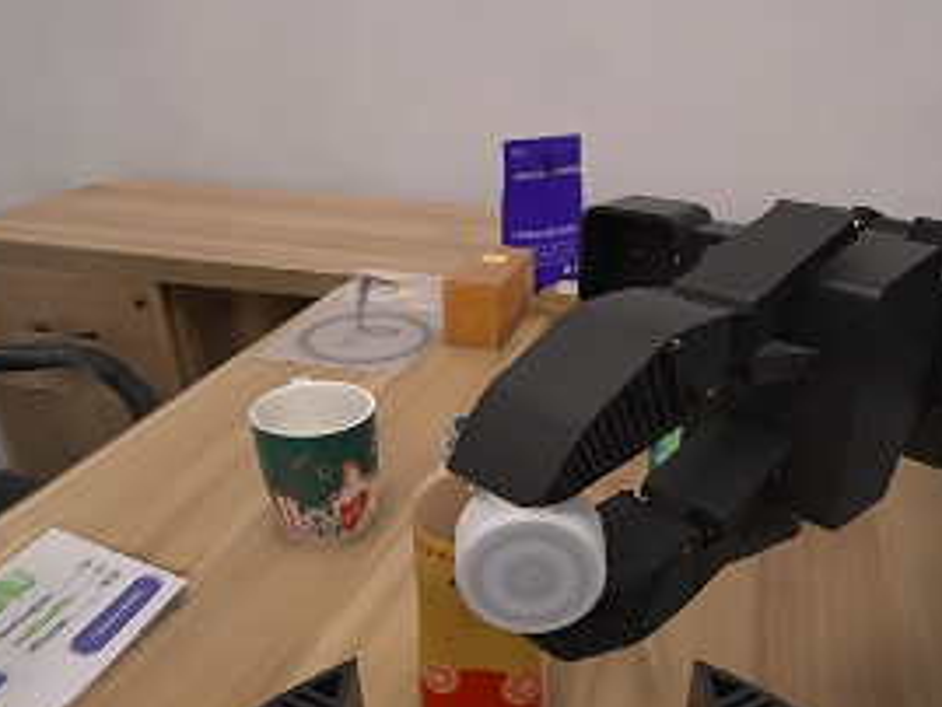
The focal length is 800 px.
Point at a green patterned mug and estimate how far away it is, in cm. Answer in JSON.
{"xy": [309, 491], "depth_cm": 57.0}
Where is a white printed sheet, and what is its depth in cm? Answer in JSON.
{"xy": [40, 635], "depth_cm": 51.1}
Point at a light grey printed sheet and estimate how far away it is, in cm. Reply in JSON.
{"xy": [376, 330], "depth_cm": 96.8}
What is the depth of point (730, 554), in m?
0.222
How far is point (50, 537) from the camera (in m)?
0.587
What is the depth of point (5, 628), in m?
0.517
